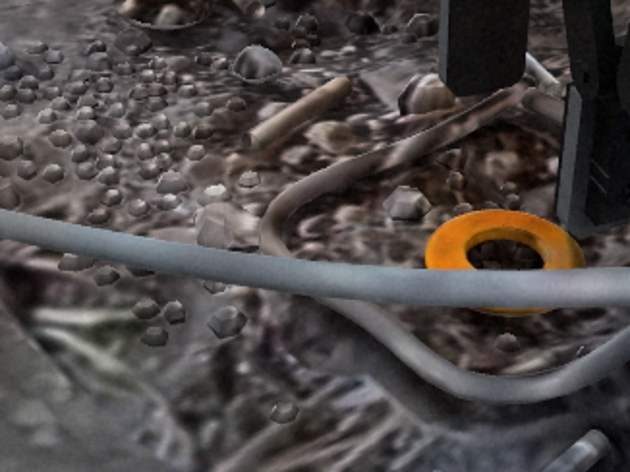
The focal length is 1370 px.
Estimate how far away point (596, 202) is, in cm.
29.7
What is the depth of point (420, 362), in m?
0.31
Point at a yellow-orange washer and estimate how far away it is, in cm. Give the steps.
Position in the image: (501, 223)
Edge pixels: (429, 238), (573, 238)
Apparent size = 573 - 429 = 144 px
Real size: about 3.7 cm
Distance = focal length * real size / apparent size = 1370 * 3.7 / 144 = 35.2 cm
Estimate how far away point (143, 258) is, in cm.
29.5
